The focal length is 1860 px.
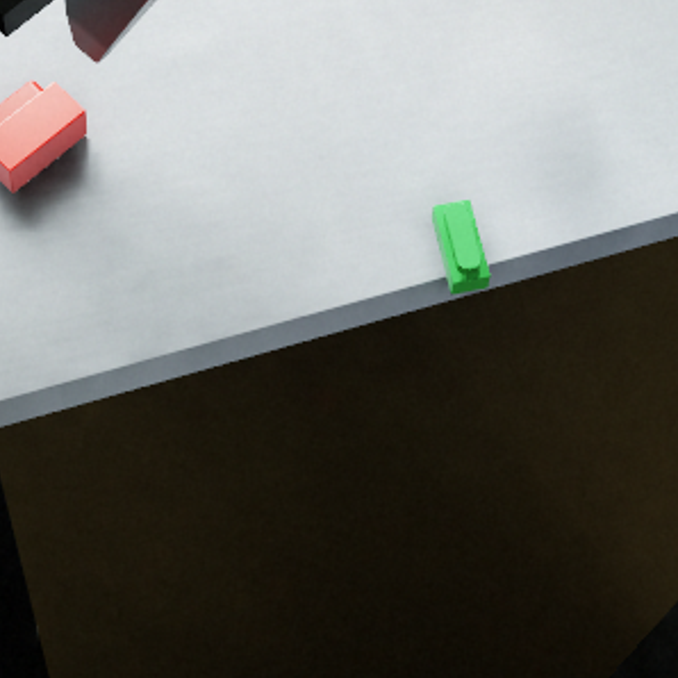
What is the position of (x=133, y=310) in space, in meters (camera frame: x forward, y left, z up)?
(0.597, 0.065, 0.009)

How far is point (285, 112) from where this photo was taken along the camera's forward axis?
2.070 feet

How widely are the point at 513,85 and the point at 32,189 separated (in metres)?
0.167

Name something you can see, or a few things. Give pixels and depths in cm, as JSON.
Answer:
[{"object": "green block", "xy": [472, 265], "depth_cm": 59.8}]

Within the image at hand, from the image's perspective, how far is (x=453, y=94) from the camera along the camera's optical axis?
0.640m

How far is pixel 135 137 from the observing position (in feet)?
2.041

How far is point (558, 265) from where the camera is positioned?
634 millimetres

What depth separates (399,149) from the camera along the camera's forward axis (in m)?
0.629

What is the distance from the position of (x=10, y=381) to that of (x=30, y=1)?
0.141 metres

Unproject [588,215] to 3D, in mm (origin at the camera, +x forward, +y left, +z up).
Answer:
(625, -84, 42)

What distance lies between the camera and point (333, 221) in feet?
2.020

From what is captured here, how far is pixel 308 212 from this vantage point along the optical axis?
2.022ft

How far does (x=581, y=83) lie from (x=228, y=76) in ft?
0.401

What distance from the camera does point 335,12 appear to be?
64.9cm
